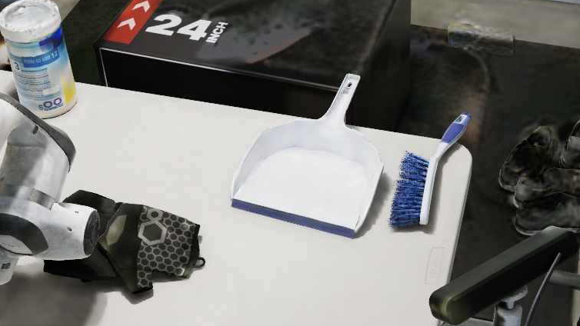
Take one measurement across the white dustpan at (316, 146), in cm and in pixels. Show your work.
Actual size: about 23.6 cm
Edge pixels: (260, 132), (383, 164)
Size in the image = sqrt((383 - 260)^2 + (164 - 132)^2) = 127 px
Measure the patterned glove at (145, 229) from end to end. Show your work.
Actual size: about 15.3 cm
Edge pixels: (127, 202), (177, 277)
Size in the image = sqrt((177 - 127)^2 + (277 - 202)^2) = 90 px
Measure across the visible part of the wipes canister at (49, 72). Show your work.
Actual size: about 10.7 cm
Edge pixels: (14, 81), (71, 67)
Size in the image = sqrt((71 - 14)^2 + (81 - 67)^2) = 59 px
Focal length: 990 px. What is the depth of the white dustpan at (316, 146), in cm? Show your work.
Depth = focal length * actual size / size in the image = 990 * 23.6 / 127 = 184.0 cm
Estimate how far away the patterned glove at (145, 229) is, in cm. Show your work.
Depth = focal length * actual size / size in the image = 990 * 15.3 / 90 = 168.3 cm
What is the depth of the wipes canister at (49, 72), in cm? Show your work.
Depth = focal length * actual size / size in the image = 990 * 10.7 / 59 = 179.5 cm
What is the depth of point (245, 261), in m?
1.62
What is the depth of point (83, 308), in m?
1.55
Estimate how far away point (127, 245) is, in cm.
159.0
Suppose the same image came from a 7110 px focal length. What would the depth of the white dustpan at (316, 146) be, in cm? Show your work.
Depth = focal length * actual size / size in the image = 7110 * 23.6 / 127 = 1321.2 cm
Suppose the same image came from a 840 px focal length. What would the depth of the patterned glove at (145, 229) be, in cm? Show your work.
Depth = focal length * actual size / size in the image = 840 * 15.3 / 90 = 142.8 cm
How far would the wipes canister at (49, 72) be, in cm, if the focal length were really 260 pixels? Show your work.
Depth = focal length * actual size / size in the image = 260 * 10.7 / 59 = 47.2 cm
